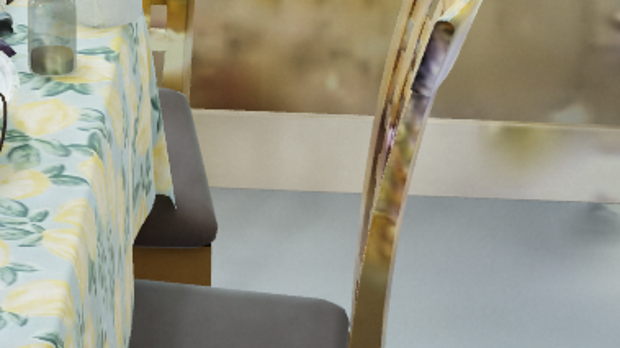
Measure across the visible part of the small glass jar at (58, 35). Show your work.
Actual span ≈ 5.2 cm
Endpoints: (27, 35), (76, 35)
Apparent span = 76 - 27 = 49 px
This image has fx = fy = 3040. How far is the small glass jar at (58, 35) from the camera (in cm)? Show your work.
Depth = focal length · actual span / apparent span = 3040 · 5.2 / 49 = 322.6 cm
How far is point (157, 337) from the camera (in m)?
3.374
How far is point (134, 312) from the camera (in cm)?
342.5
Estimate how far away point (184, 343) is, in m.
3.362
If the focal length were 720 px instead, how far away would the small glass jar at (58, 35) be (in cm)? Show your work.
Depth = focal length · actual span / apparent span = 720 · 5.2 / 49 = 76.4 cm
